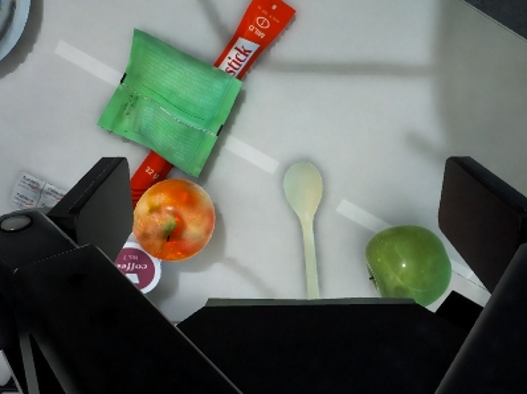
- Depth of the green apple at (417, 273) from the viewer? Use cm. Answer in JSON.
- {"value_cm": 35.4}
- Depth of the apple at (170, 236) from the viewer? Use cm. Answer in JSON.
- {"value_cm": 36.9}
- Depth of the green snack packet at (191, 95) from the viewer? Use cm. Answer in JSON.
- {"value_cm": 37.7}
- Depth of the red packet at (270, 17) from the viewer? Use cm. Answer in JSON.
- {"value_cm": 37.4}
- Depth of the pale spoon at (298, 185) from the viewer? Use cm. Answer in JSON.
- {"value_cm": 41.1}
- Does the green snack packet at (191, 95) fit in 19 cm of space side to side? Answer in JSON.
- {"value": true}
